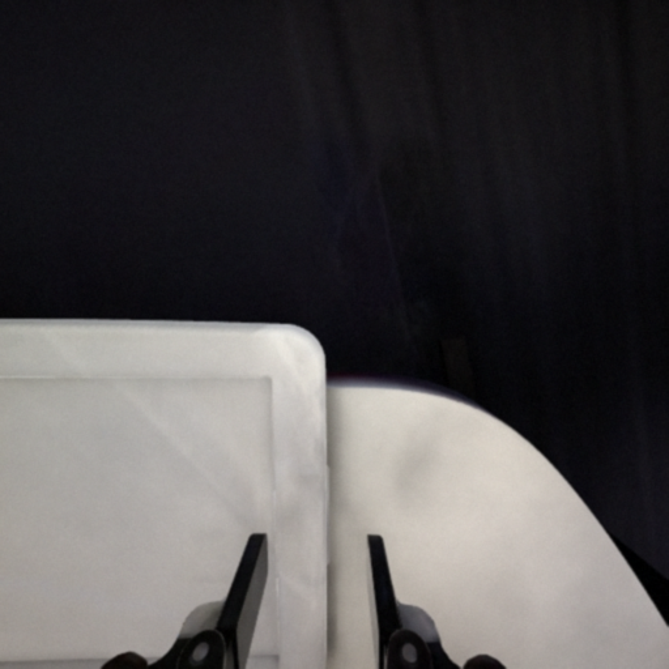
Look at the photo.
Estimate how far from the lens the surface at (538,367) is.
917 mm
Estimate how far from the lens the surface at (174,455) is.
135 mm
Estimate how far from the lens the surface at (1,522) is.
138 mm
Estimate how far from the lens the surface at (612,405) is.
938 mm
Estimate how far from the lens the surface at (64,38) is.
771 mm
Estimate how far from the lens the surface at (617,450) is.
959 mm
